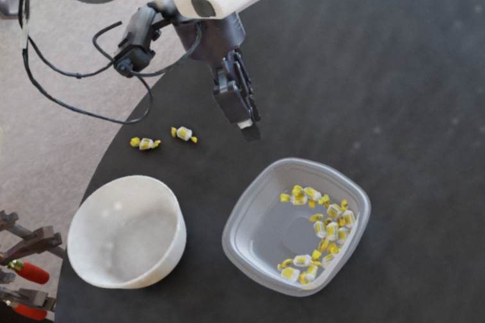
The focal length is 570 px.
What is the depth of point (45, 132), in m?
1.974
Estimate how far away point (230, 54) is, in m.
0.700
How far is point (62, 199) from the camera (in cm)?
183.4
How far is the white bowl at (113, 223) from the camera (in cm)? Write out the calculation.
Real span ≈ 16.3 cm
Opposite edges: (68, 232), (186, 232)
Span in the image = 186 - 68 = 118 px
Distance = focal length * real span / span in the image = 570 * 16.3 / 118 = 78.7 cm
